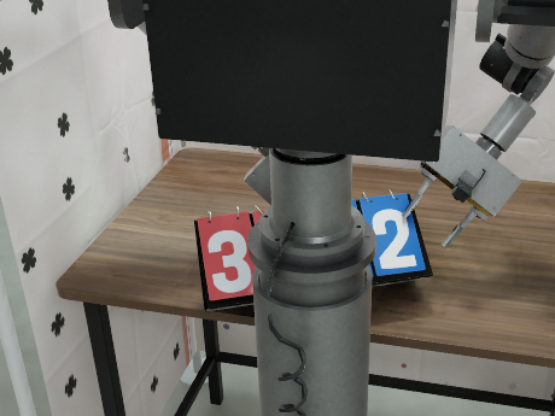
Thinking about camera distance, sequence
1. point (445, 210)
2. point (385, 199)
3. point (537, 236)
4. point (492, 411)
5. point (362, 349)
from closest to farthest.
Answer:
1. point (362, 349)
2. point (385, 199)
3. point (537, 236)
4. point (445, 210)
5. point (492, 411)

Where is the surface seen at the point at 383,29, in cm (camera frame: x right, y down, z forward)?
(10.4, -17.6, 76.6)

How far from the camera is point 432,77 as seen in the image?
77.6 centimetres

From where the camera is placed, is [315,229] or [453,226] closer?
[315,229]

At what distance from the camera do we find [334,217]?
0.939 m

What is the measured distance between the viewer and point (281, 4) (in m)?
0.780

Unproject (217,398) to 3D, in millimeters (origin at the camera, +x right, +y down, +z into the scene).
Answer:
(-162, 520, 2124)

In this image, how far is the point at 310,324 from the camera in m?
0.972

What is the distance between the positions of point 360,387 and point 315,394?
72mm

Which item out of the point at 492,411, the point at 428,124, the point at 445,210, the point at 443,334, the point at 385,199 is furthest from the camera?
the point at 492,411

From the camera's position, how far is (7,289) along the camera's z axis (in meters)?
2.667

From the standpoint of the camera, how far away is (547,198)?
5.162 feet

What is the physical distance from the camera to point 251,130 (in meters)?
0.857

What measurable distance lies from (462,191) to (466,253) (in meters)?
0.235

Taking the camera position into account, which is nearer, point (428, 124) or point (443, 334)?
point (428, 124)

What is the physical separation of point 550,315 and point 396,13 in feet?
2.228

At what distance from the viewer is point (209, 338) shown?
2027 mm

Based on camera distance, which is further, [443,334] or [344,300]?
[443,334]

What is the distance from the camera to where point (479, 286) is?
1306 millimetres

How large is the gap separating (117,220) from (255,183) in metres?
0.371

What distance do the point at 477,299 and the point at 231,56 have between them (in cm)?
66.8

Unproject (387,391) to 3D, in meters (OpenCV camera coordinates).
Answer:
(0.309, 0.514, 2.155)

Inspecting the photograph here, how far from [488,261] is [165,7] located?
2.640ft
